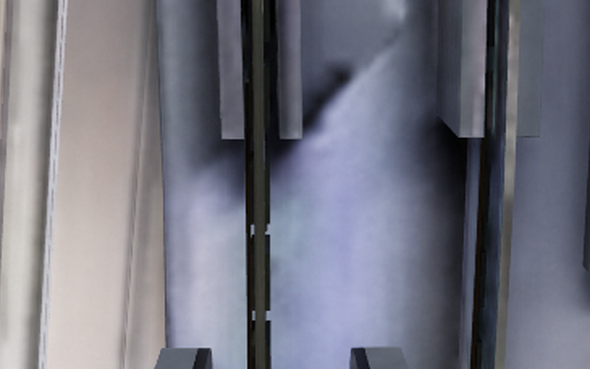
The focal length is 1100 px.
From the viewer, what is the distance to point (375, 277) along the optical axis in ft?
0.633

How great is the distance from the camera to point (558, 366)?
0.198 metres

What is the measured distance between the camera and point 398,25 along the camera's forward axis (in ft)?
0.601

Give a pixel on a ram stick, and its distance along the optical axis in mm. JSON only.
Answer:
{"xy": [259, 26], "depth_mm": 152}

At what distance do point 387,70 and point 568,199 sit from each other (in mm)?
39

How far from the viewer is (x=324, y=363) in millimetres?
196

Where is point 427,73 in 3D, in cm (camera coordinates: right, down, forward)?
(2.2, -1.9, 18.5)

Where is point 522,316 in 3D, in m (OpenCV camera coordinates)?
(0.040, 0.023, 0.195)

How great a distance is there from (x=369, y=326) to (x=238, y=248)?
1.07 inches

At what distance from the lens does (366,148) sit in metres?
0.188

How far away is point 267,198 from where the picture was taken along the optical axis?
16.8cm

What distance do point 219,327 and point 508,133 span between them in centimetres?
6.7

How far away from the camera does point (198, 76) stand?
0.605 ft

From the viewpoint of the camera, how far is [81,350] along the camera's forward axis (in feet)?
0.659
